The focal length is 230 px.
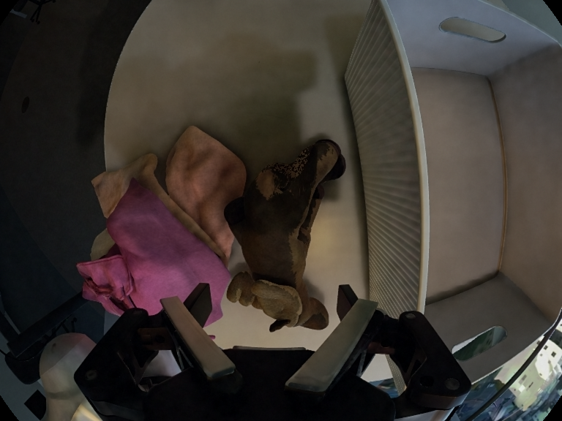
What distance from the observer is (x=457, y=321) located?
235 millimetres

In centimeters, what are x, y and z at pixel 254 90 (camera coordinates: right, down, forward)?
(-3.2, -14.4, 25.3)

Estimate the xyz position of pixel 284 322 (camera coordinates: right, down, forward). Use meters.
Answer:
(0.003, 0.111, 0.211)

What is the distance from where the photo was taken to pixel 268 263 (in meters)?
0.212

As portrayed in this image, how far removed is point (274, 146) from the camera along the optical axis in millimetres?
264

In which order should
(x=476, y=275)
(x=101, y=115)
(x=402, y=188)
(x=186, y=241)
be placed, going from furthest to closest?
1. (x=101, y=115)
2. (x=476, y=275)
3. (x=186, y=241)
4. (x=402, y=188)

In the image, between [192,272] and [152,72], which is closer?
[192,272]

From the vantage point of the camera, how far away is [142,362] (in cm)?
8.3

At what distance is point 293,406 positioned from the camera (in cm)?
5.3

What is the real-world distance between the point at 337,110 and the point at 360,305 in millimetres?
228

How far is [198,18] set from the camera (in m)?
0.234

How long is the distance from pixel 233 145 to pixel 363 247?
0.205 metres

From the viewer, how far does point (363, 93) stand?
0.190 metres

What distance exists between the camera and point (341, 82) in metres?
0.246

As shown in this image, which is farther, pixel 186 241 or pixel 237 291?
pixel 237 291

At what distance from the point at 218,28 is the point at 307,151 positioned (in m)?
0.215

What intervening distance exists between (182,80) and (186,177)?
136mm
